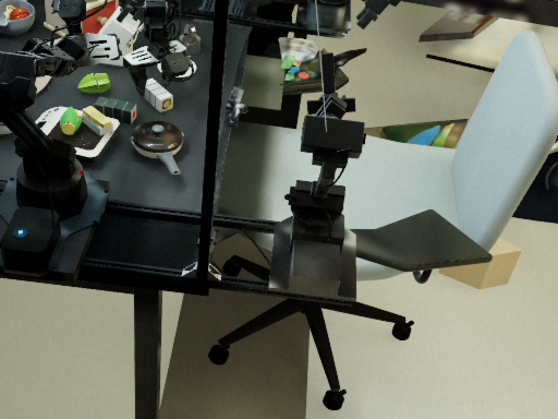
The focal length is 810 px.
[request] Can you tell me whether the plastic bag at (298, 46) or the dark pot lid at (146, 139) is closer to the camera?
[reply] dark pot lid
[request] Which of these two is further from the camera: the frying pan at (170, 164), the surface at (316, 66)?
[reply] surface at (316, 66)
[request] Q: distance between the frying pan at (170, 164) and the dark pot lid at (146, 139)? (in m)
[reply] 0.10
[request] The surface at (201, 186) is how far from the camera? (in m)
[reply] 1.76
[request] Depth of the surface at (164, 208) from the viewer? (in m)
[reply] 1.66
[request] Find the depth of the surface at (68, 199). (in m)
[reply] 1.54
[request] How far into the scene is the surface at (56, 220), counting from the camera? (in m)
[reply] 1.50
